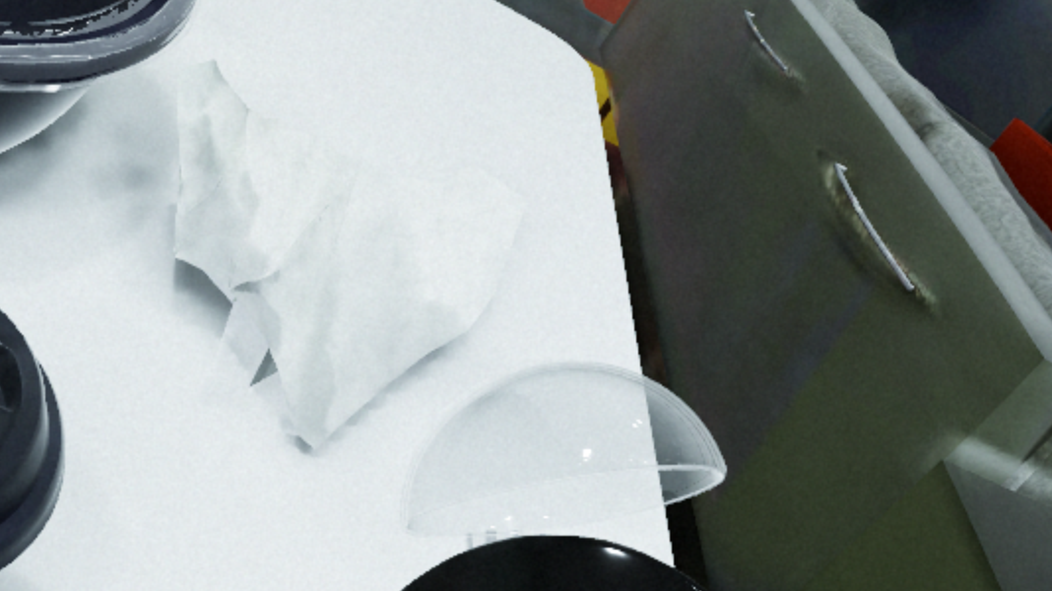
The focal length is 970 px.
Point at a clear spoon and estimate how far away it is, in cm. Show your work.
Position in the image: (658, 452)
Edge pixels: (403, 476), (695, 415)
Apparent size = √((695 − 403)² + (476 − 415)²) = 298 px
Physical size ≈ 4.6 cm
Depth = focal length × physical size ÷ apparent size = 970 × 4.6 ÷ 298 = 15.0 cm
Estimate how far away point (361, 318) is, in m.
0.412
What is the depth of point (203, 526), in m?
0.297
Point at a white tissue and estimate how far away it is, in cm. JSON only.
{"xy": [328, 282], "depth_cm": 41.6}
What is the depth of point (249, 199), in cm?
37.6
